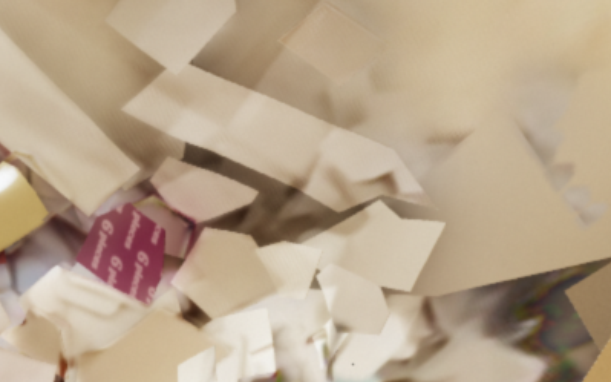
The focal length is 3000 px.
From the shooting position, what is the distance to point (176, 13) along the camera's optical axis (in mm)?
2748

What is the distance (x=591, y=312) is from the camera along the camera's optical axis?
2636 millimetres

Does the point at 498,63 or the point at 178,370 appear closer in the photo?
the point at 178,370

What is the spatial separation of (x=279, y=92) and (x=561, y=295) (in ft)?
1.038

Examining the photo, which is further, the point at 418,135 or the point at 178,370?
the point at 418,135

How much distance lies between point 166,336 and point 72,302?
88 millimetres

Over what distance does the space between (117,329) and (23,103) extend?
232mm

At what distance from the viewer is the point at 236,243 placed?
264.3 centimetres

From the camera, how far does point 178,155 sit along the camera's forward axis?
2.678 metres

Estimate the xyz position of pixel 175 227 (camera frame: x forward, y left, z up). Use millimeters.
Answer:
(2645, 115, -32)

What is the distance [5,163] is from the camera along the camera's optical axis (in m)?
2.636

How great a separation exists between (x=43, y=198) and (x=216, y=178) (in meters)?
0.156

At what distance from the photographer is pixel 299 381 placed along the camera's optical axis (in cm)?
258.3

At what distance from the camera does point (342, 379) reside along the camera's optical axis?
257.0cm

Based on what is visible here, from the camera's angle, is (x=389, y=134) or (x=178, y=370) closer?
(x=178, y=370)

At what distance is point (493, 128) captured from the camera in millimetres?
2720

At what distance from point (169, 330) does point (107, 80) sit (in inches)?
10.07

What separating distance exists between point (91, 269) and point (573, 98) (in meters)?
0.475

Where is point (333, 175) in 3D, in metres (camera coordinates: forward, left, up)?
(2.684, -0.025, 0.014)

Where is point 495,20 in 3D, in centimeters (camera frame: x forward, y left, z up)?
(277.8, -17.5, 15.7)

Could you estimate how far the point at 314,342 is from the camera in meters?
2.604
